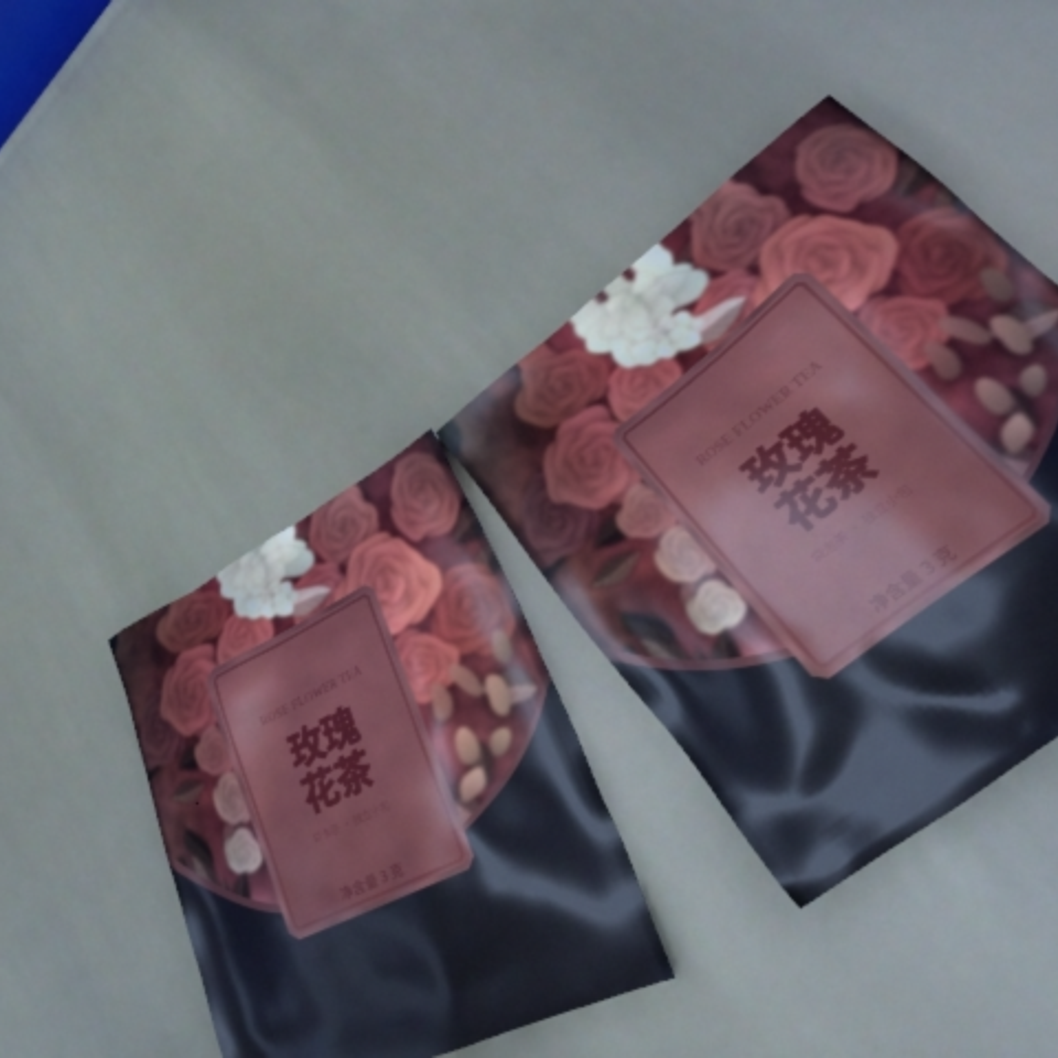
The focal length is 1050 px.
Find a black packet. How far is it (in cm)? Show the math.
Pixel: (369, 878)
Opposite edges: (266, 541), (461, 1049)
Apparent size = sqrt((461 - 266)^2 + (1049 - 541)^2) = 544 px
Physical size ≈ 9.2 cm
Distance = focal length * physical size / apparent size = 1050 * 9.2 / 544 = 17.8 cm
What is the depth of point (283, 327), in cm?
20.3
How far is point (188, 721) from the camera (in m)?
0.195
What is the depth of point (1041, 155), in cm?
14.7
